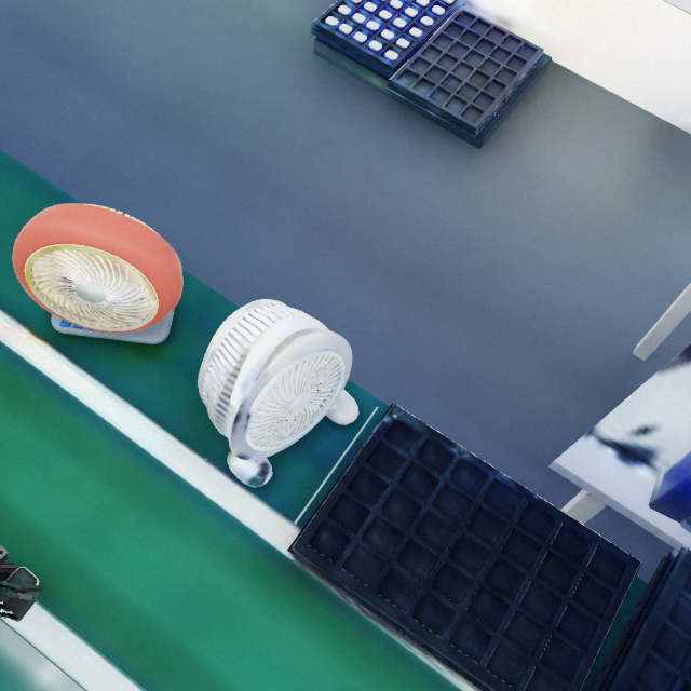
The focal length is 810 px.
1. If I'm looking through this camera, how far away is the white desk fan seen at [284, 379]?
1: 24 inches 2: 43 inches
2
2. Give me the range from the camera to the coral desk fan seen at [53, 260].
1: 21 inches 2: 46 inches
2
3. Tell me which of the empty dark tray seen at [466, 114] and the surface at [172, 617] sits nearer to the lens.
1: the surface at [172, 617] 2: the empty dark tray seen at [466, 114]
1
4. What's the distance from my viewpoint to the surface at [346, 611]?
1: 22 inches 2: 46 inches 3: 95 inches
2
